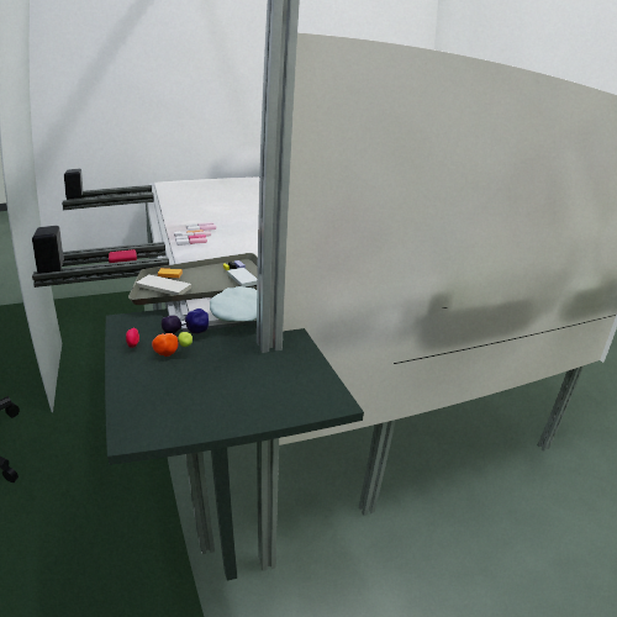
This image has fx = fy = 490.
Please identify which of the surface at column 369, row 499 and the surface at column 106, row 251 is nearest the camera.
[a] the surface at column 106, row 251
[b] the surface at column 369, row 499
a
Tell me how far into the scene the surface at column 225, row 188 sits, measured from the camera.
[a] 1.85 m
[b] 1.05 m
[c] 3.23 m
a
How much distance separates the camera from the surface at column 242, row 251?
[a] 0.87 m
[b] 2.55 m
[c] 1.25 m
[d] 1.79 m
c
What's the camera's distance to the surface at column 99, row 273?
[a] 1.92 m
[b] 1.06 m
b
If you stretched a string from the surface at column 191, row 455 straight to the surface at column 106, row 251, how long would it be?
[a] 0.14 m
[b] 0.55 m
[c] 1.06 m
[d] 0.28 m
b
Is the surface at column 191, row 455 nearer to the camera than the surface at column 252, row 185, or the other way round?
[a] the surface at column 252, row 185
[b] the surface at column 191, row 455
b
